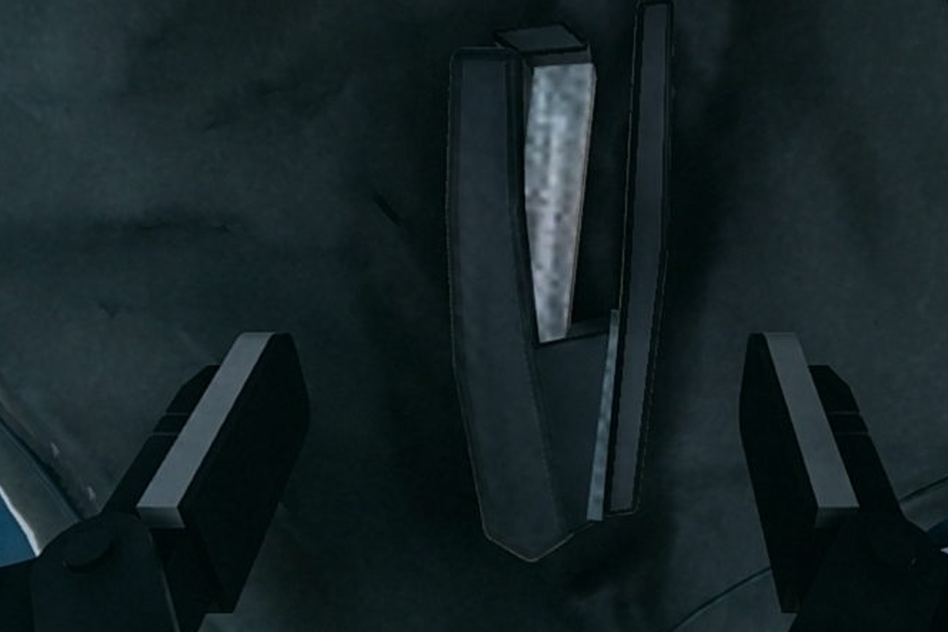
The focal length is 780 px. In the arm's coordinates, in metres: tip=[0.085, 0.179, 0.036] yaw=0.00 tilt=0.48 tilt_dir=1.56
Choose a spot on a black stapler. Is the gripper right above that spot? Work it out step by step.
Black stapler: at (544, 390)
Where the gripper would land: (539, 314)
Gap right in the image ≈ 0.002 m
Gap up in the image ≈ -0.017 m
Image right, in the arm's axes = (cos(yaw), sin(yaw)) = (cos(0.00), sin(0.00)) = (1.000, 0.000)
Image up, in the arm's axes = (-sin(yaw), cos(yaw)) = (0.000, 1.000)
Move = gap right × image right + gap up × image up = 0.002 × (1.000, 0.000) + (-0.017) × (0.000, 1.000) = (0.002, -0.017) m
Goal = tip + move = (0.085, 0.179) + (0.002, -0.017) = (0.087, 0.162) m
Length of the move = √(0.002² + (-0.017)²) = 0.017 m
Lined up (within 0.02 m)? 0.017 < 0.02, so yes
